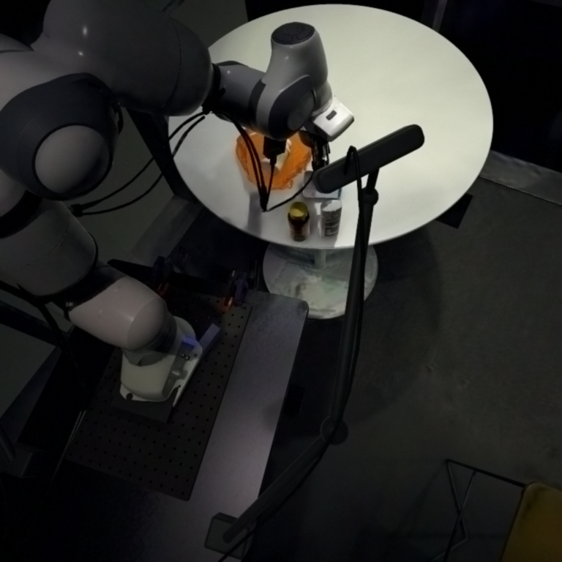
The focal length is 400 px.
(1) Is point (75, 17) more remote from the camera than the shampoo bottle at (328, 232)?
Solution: no
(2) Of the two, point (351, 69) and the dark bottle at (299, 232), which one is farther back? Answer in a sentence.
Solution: Point (351, 69) sits farther back.
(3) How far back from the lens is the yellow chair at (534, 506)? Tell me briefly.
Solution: 0.974 metres.
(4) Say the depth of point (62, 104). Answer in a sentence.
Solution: Point (62, 104) sits about 0.337 metres away.
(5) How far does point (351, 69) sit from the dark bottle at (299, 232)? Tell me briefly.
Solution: 0.604 metres
